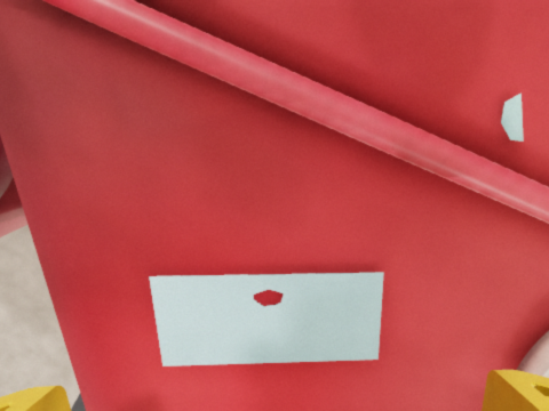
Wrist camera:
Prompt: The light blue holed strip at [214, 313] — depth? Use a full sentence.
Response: Relative to the camera, the light blue holed strip at [214, 313] sits at a depth of 125 mm.

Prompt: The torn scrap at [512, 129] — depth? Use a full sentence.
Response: Relative to the camera, the torn scrap at [512, 129] sits at a depth of 104 mm.

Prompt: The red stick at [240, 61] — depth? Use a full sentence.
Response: Relative to the camera, the red stick at [240, 61] sits at a depth of 95 mm.

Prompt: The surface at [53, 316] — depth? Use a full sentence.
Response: Relative to the camera, the surface at [53, 316] sits at a depth of 994 mm.

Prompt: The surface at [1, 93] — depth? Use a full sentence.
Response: Relative to the camera, the surface at [1, 93] sits at a depth of 108 mm.

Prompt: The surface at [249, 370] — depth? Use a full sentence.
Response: Relative to the camera, the surface at [249, 370] sits at a depth of 133 mm.

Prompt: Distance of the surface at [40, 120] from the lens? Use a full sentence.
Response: The surface at [40, 120] appears at a camera distance of 109 mm.

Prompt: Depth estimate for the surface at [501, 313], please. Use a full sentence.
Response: The camera sees the surface at [501, 313] at a depth of 125 mm.

